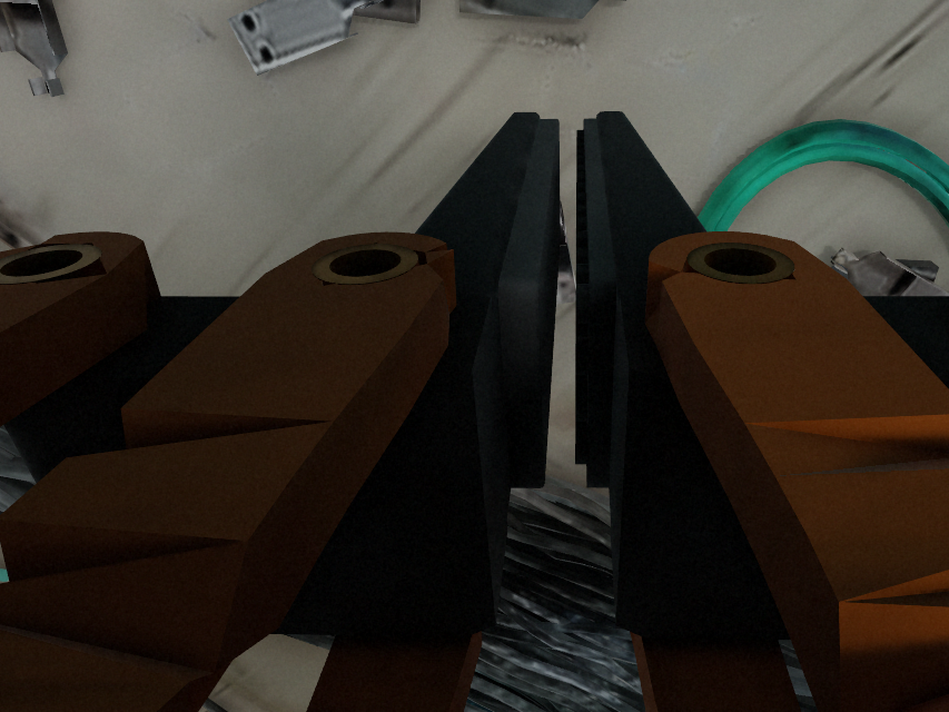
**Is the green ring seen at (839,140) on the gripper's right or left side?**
In this image, the green ring seen at (839,140) sits on the gripper's right.

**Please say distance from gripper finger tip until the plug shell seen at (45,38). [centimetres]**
The gap from the gripper tips to the plug shell seen at (45,38) is around 13.3 cm.

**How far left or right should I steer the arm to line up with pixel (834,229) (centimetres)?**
Measured left/right from the fingertips, pixel (834,229) sits 6.8 cm to the right.

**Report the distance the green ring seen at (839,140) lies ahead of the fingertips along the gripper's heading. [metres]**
The forward offset of the green ring seen at (839,140) from the gripper's fingertips along the gripper's axis is 0.051 m.

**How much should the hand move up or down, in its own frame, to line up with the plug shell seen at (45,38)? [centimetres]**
For the arm to point straight at the plug shell seen at (45,38), its up/down shift in the gripper's frame is 1.6 cm up.

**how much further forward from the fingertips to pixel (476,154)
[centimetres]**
Looking down the gripper's axis, the fingertips are behind pixel (476,154) by 5.7 cm.

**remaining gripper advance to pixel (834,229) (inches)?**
Along the gripper's pointing direction, pixel (834,229) lies ahead of the fingertips by 2.3 in.

